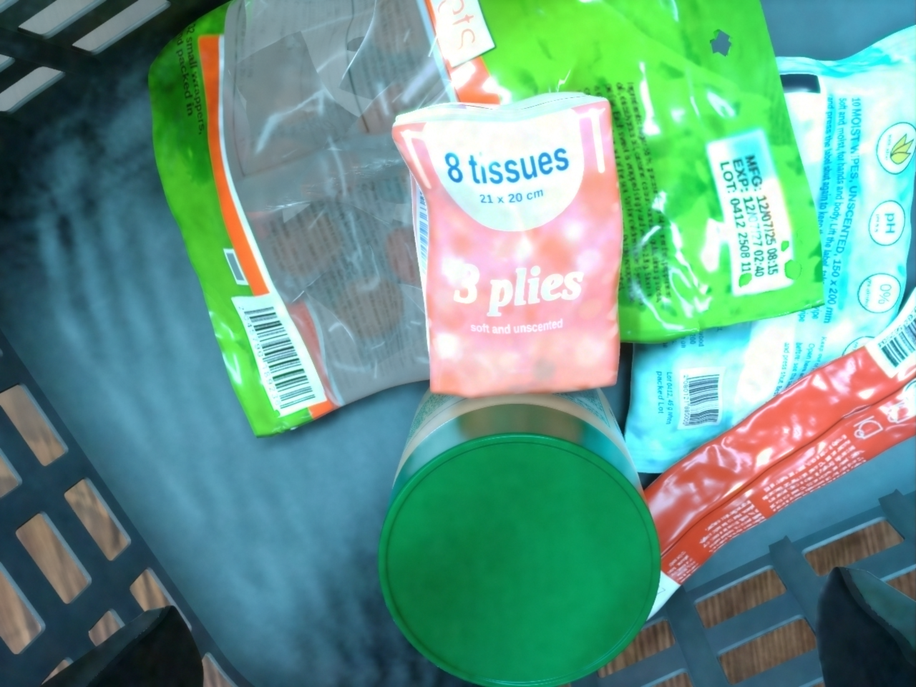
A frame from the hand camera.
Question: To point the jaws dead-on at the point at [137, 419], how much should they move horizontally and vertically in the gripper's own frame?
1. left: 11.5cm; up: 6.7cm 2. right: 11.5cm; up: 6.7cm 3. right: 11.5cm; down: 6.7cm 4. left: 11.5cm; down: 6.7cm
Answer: 4. left: 11.5cm; down: 6.7cm

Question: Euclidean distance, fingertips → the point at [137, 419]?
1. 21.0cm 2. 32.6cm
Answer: 1. 21.0cm

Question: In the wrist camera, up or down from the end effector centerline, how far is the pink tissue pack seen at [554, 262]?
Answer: up: 0.9cm

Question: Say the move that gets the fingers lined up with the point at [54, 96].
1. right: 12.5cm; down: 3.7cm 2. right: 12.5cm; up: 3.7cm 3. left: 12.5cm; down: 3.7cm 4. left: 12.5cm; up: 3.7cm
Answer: 4. left: 12.5cm; up: 3.7cm

